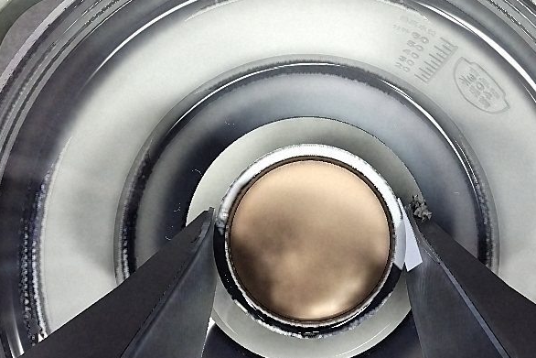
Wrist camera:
Q1. How far left/right must the TCP travel to sit in line with the green electric pot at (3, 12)? No need to be exact.
A1. left: 12 cm

Q2. Question for the scene: gripper goes 20 cm ahead in its facing direction — is the green electric pot still beyond it? Write 1 for yes and 0 for no.
A2. 0

